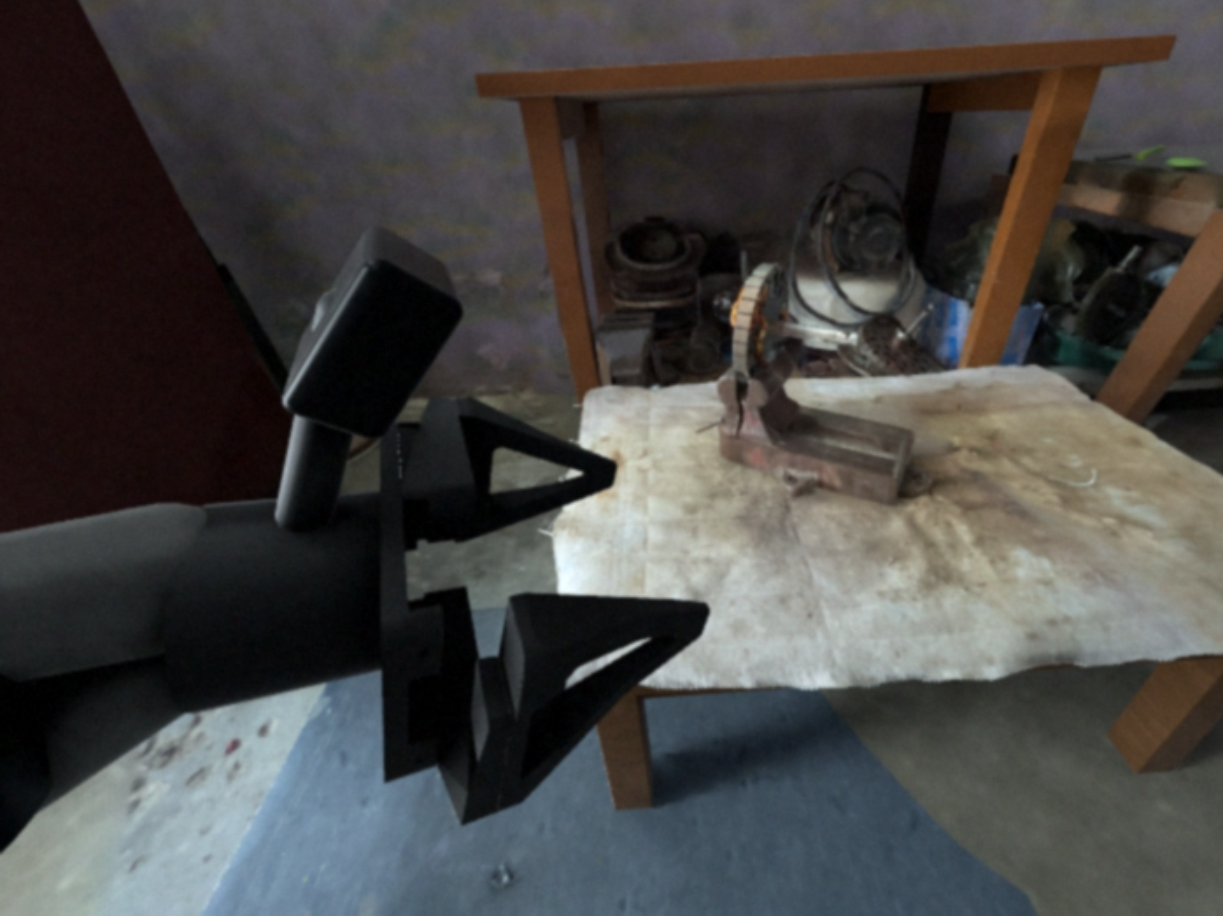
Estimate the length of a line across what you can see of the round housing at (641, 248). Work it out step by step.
Physical span ≈ 24.0 cm
Edges: (602, 248), (703, 248)
Span in pixels = 703 − 602 = 101 px
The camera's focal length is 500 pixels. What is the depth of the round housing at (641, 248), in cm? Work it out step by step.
Depth = focal length × physical span / span in pixels = 500 × 24.0 / 101 = 118.8 cm
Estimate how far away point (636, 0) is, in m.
1.089
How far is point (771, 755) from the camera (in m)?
0.675
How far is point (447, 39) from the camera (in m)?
1.127
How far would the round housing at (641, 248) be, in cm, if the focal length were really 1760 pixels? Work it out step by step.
Depth = focal length × physical span / span in pixels = 1760 × 24.0 / 101 = 418.2 cm
